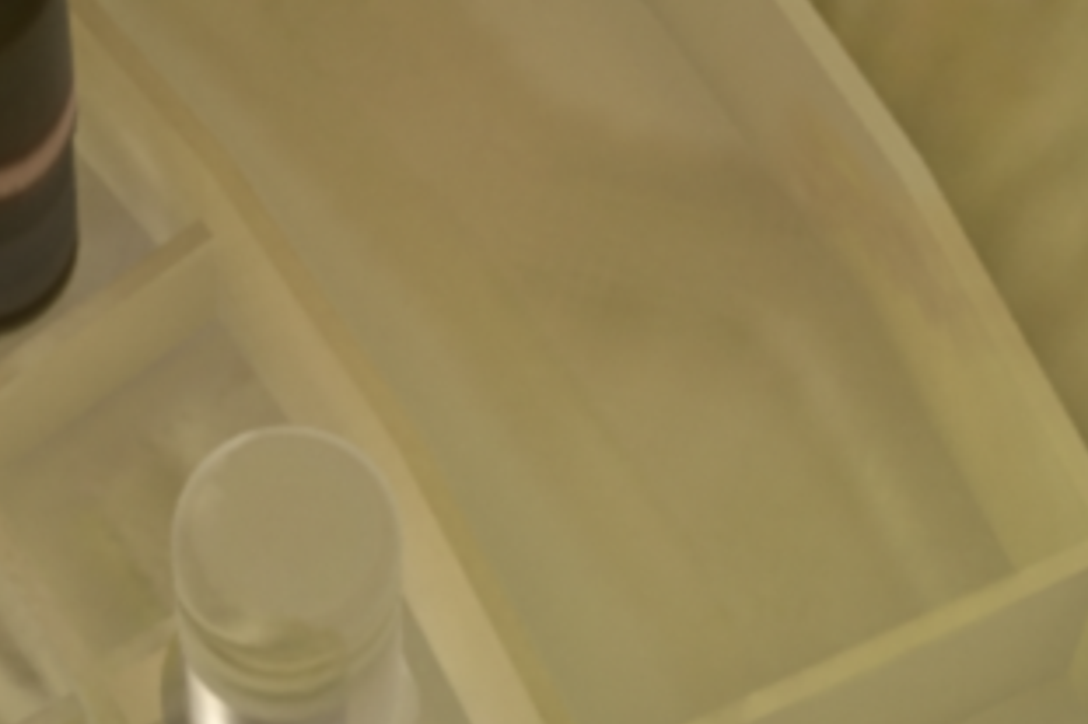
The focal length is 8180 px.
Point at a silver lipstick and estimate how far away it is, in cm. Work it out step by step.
Location: (295, 519)
Edge pixels: (178, 624), (401, 624)
Apparent size = 401 - 178 = 223 px
Real size ≈ 1.7 cm
Depth = focal length * real size / apparent size = 8180 * 1.7 / 223 = 62.4 cm
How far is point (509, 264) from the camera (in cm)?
70.3
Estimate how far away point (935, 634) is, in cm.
65.4
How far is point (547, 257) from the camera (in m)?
0.703
